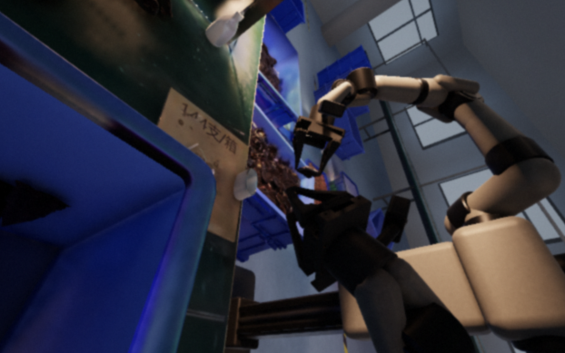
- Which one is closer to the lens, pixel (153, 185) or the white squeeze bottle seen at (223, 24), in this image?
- Pixel (153, 185).
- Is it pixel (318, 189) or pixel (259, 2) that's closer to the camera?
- Pixel (259, 2).
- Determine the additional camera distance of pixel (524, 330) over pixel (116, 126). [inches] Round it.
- Roughly 11 inches.
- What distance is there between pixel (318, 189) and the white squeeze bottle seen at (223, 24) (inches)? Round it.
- Roughly 83 inches.
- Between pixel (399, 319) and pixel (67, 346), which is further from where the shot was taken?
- Pixel (399, 319).
